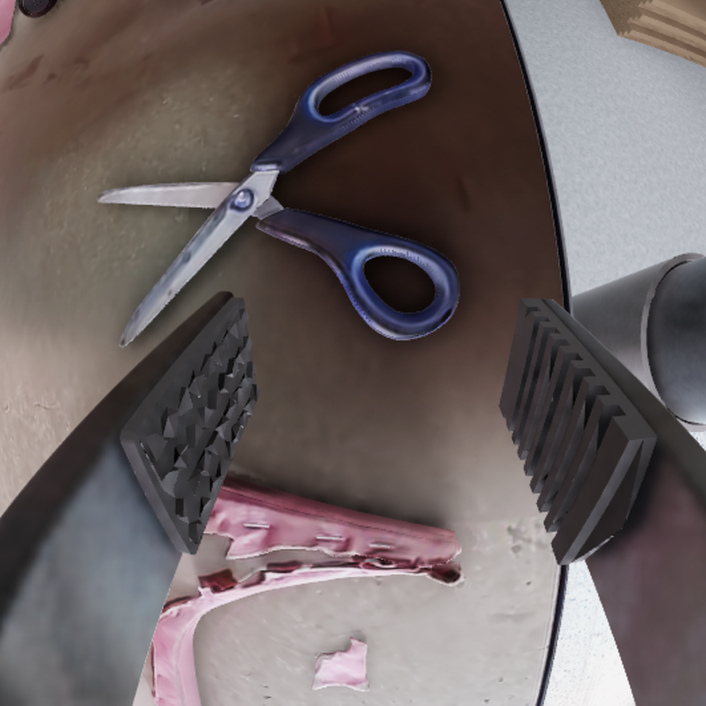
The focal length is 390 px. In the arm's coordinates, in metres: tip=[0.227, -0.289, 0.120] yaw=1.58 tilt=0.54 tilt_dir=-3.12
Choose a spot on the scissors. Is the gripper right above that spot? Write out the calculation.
Scissors: at (345, 257)
Going straight down, the gripper lands at: (383, 359)
Error right in the image ≈ -0.018 m
Error up in the image ≈ 0.042 m
Image right, in the arm's axes = (cos(yaw), sin(yaw)) = (cos(1.58), sin(1.58)) = (-0.009, 1.000)
Image up, in the arm's axes = (-sin(yaw), cos(yaw)) = (-1.000, -0.009)
Move = error right × image right + error up × image up = -0.018 × (-0.009, 1.000) + 0.042 × (-1.000, -0.009) = (-0.042, -0.018) m
Target = tip + move = (0.227, -0.289) + (-0.042, -0.018) = (0.185, -0.307) m
Length of the move = √((-0.042)² + (-0.018)²) = 0.046 m
Lined up (within 0.02 m)? 0.046 ≥ 0.02, so no
